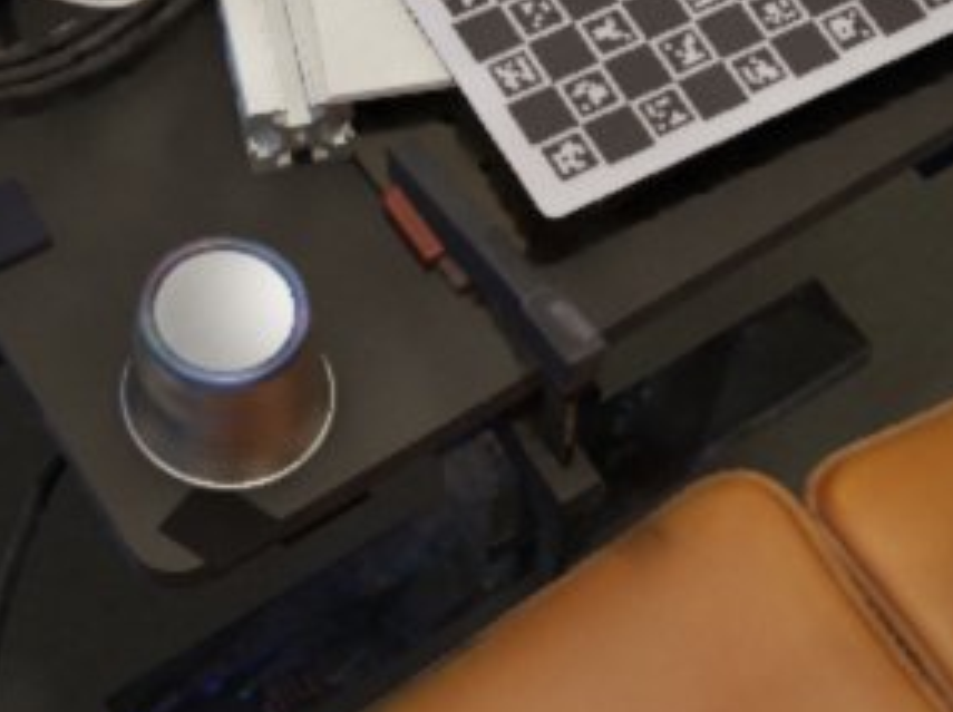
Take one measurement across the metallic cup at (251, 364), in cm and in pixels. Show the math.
Real span ≈ 6.6 cm
Edges: (127, 364), (327, 364)
Span in pixels = 327 − 127 = 200 px
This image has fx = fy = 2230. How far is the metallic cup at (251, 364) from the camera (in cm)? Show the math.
Depth = focal length × real span ÷ span in pixels = 2230 × 6.6 ÷ 200 = 73.6 cm
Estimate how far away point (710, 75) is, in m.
0.815
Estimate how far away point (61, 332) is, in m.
0.793
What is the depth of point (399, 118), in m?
0.846
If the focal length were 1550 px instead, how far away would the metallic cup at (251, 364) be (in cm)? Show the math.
Depth = focal length × real span ÷ span in pixels = 1550 × 6.6 ÷ 200 = 51.1 cm
